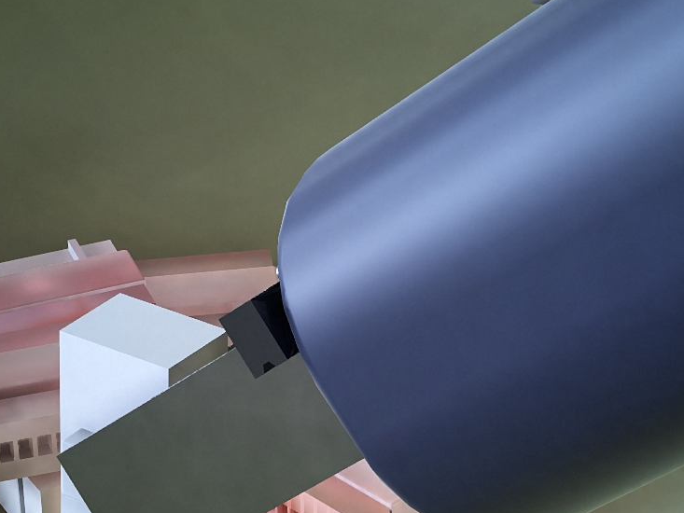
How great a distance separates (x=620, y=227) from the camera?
1.415 ft

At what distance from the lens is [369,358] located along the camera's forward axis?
17.89 inches

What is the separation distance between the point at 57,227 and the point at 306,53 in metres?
0.068

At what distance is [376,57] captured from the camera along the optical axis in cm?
79.8

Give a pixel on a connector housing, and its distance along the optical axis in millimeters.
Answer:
(67, 290), 689 millimeters

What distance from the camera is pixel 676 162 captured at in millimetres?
425

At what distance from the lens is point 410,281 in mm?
449

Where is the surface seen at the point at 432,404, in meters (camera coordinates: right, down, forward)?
(0.009, 0.014, 0.452)

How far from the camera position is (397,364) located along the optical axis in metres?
0.453

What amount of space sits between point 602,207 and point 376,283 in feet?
0.097

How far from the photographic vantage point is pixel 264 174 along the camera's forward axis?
0.766 m

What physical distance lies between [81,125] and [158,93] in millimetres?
16

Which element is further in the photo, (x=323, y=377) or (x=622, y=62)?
(x=323, y=377)

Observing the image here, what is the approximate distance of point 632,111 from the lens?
42.7 centimetres

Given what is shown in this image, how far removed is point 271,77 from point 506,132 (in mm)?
356

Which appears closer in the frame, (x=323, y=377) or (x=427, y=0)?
(x=323, y=377)

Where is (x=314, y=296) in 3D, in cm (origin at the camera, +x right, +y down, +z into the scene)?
(-0.3, 0.4, 45.8)

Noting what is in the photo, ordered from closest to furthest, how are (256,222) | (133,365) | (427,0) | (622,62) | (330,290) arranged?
(622,62) → (330,290) → (133,365) → (256,222) → (427,0)
